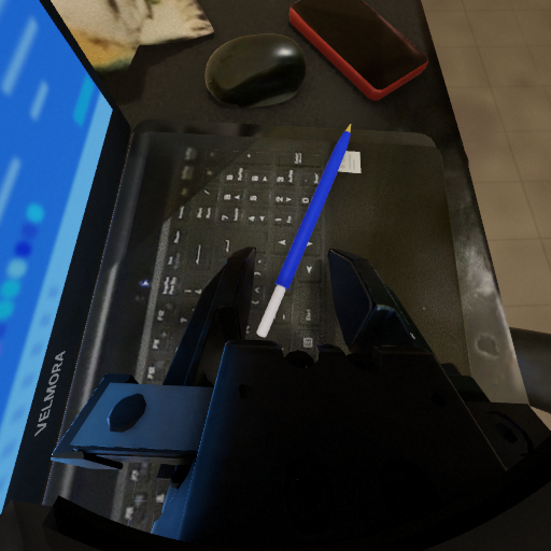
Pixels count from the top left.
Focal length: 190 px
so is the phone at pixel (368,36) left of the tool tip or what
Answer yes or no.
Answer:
no
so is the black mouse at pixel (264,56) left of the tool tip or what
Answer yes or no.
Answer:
yes
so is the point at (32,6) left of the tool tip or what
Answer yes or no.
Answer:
yes
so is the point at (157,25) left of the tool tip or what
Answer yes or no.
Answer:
yes
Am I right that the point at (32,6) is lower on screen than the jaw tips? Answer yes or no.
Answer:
no
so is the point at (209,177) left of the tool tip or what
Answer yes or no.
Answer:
yes
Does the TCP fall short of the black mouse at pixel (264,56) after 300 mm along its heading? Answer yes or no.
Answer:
no
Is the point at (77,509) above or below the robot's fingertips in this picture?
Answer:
below
